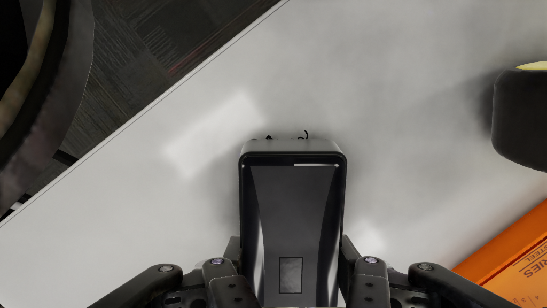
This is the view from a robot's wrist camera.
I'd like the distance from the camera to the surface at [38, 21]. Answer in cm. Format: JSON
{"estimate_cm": 1.4}
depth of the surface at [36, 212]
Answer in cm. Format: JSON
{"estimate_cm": 17.9}
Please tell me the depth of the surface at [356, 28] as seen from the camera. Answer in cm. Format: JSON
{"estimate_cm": 15.3}
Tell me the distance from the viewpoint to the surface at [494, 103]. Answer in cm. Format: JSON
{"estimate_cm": 14.6}
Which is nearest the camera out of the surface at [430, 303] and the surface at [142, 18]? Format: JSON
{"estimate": "surface at [430, 303]"}
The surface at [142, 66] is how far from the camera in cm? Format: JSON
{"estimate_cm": 118.5}
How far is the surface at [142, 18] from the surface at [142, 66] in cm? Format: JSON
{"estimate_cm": 16.3}
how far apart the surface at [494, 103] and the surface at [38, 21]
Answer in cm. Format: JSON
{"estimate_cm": 17.2}
